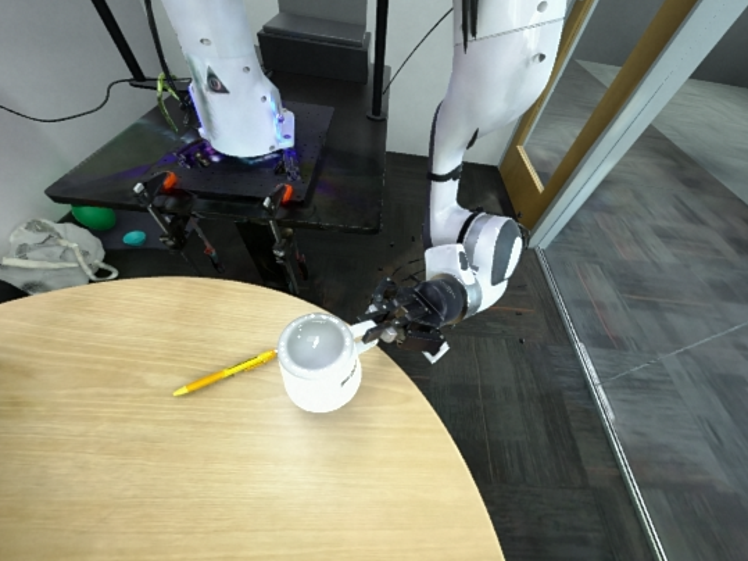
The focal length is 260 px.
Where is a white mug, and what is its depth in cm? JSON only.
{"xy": [328, 343], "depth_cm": 26.5}
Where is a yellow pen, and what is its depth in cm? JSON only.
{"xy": [253, 361], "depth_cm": 36.5}
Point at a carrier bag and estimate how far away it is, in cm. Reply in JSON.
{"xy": [72, 258], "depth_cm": 121.0}
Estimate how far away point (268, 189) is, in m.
0.51
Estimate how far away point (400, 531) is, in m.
0.29
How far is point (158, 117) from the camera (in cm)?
63.6
